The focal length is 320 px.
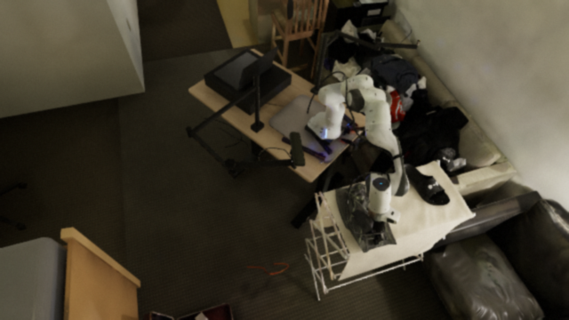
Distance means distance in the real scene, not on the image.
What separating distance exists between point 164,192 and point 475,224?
238.6cm

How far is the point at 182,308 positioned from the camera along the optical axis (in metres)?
2.253

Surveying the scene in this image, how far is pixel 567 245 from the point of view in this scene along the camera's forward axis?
1857mm

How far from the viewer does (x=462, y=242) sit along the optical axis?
2215mm

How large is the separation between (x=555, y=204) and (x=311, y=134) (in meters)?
1.559

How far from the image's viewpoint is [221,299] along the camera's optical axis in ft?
7.553

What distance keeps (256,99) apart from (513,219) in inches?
73.73

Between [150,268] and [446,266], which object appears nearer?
[446,266]

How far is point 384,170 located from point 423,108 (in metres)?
0.649

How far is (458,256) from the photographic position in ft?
7.005

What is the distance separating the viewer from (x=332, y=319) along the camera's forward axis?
7.415ft

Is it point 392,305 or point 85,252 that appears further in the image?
point 392,305

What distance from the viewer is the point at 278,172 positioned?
9.671 ft

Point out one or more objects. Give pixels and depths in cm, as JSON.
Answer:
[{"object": "black cloth", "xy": [417, 137], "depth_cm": 245.3}, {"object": "folding stand", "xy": [340, 251], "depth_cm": 153.4}, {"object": "dark crumpled clothing", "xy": [395, 77], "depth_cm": 262.4}, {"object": "black flip flop", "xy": [440, 196], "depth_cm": 166.8}, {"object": "beige cushion", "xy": [488, 154], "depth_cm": 221.1}]

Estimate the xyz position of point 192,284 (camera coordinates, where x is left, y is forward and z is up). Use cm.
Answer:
(68.3, 235.2, -92.0)

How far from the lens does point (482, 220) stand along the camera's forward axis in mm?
2027

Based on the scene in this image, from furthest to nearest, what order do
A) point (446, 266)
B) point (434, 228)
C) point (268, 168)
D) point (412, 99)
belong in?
point (268, 168) → point (412, 99) → point (446, 266) → point (434, 228)

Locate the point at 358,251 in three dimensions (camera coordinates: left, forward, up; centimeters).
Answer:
(-35.3, 150.6, -43.3)
